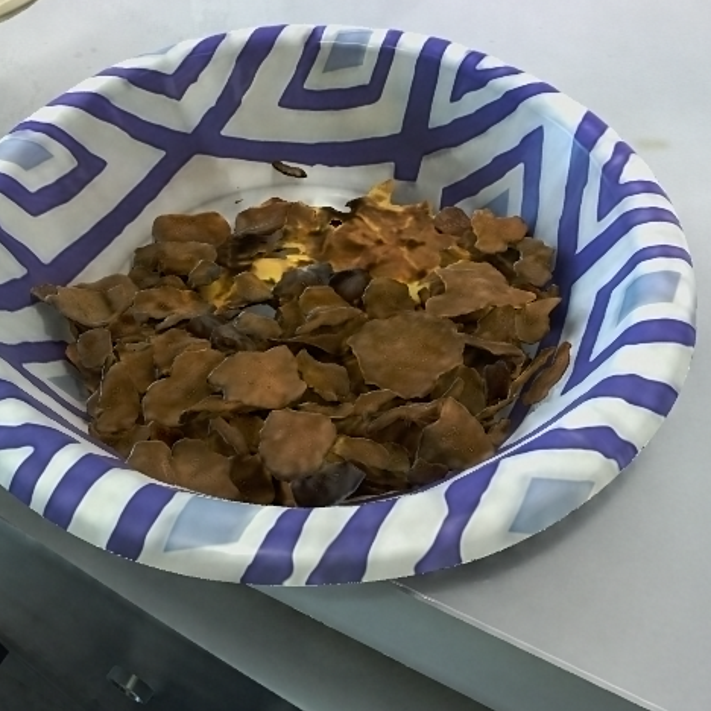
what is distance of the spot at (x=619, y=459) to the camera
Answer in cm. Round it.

12 cm from the camera.

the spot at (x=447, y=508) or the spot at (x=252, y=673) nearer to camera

That's the spot at (x=447, y=508).

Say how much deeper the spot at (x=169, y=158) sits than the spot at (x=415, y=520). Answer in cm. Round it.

Looks like 8 cm.

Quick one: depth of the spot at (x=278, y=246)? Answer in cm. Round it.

19 cm or so.

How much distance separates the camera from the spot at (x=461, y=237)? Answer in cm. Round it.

It's 19 cm away.

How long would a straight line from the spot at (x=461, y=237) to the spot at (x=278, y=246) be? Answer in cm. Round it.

My estimate is 5 cm.

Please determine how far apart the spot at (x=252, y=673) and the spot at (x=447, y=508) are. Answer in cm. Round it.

It comes to 9 cm.

